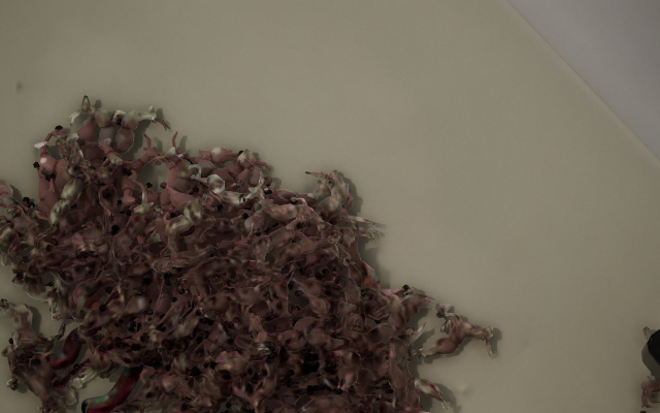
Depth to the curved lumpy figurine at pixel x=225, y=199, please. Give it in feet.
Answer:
5.6
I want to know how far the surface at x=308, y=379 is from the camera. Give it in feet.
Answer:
5.5
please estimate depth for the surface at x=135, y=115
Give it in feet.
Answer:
5.7
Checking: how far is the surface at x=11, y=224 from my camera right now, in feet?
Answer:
5.6
